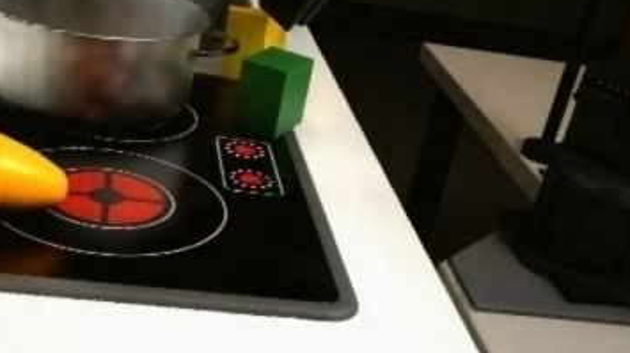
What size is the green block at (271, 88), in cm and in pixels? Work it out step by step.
Physical size ≈ 5.0 cm
Edge pixels: (262, 135), (280, 49)
Size in pixels = √((280 − 262)² + (135 − 49)²) = 88 px
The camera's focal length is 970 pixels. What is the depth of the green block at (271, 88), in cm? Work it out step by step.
Depth = focal length × physical size / size in pixels = 970 × 5.0 / 88 = 55.1 cm
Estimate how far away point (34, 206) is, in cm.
38.8
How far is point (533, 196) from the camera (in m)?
0.92
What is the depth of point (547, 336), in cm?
65.6
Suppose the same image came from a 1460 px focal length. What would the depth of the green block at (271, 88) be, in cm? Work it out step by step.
Depth = focal length × physical size / size in pixels = 1460 × 5.0 / 88 = 83.0 cm
